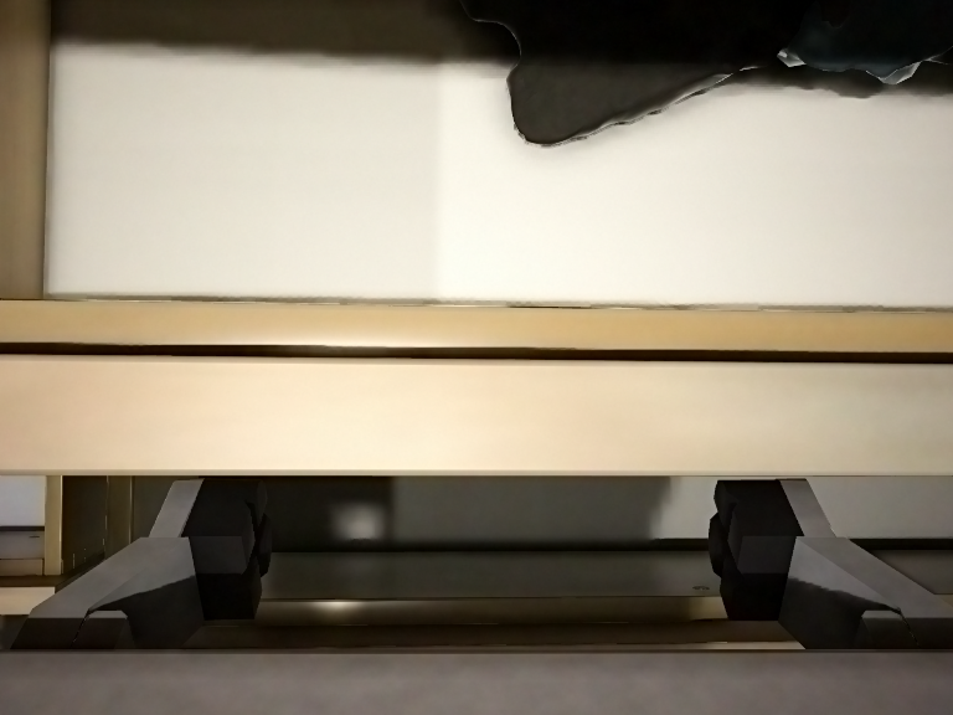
> Suppose you drive the end effector forward by 26 cm. Would you still come up short of point (325,62)?
1: Yes
2: No
2
> how far to point (908,227) from the fingertips
1: 23.7 cm
2: 14.7 cm
3: 61.5 cm
4: 38.2 cm
1
> wrist cam: point (325,62) above or below the jaws' center line, how far
1: 3.1 cm down
2: 3.1 cm up
2
> How long is a straight line from the fingertips to point (209,260)?
1: 39.9 cm
2: 18.4 cm
2
> Tell me the sideways offset of point (325,62) relative to the end effector.
1: 5.3 cm to the left
2: 5.3 cm to the right
1
